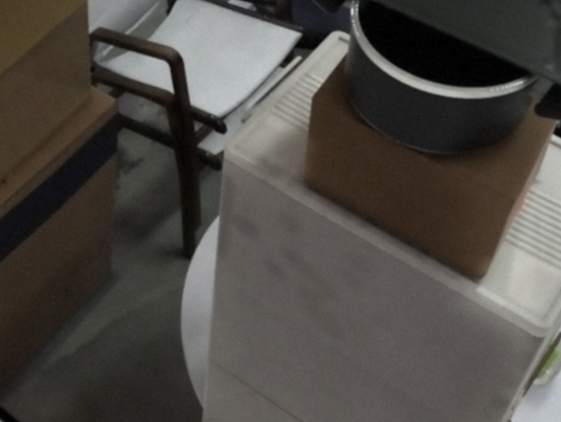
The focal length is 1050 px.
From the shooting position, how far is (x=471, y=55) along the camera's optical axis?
134.6 cm

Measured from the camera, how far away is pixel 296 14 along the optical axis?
3218 millimetres

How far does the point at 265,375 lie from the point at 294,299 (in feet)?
0.812

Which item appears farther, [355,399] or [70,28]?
[70,28]

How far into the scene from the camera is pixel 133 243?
321.6 centimetres

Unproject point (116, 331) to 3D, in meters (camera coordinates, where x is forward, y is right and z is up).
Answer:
(3.025, -0.471, -0.345)

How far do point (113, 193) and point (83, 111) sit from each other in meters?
0.362

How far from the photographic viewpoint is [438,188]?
1.261 meters

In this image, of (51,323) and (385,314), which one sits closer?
(385,314)

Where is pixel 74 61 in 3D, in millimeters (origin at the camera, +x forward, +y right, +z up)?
(2390, -477, 345)

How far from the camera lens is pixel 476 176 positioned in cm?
122.4

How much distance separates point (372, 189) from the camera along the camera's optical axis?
1.331m

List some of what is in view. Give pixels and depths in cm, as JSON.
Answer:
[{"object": "dark flat tray", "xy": [552, 44], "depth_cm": 119.8}, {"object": "chair", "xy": [224, 52], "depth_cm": 297.9}]

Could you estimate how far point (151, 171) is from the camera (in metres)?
3.395

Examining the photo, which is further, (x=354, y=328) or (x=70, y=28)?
(x=70, y=28)

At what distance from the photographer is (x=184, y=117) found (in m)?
2.721

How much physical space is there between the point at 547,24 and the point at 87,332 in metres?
2.062

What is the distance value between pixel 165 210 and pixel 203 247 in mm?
1008
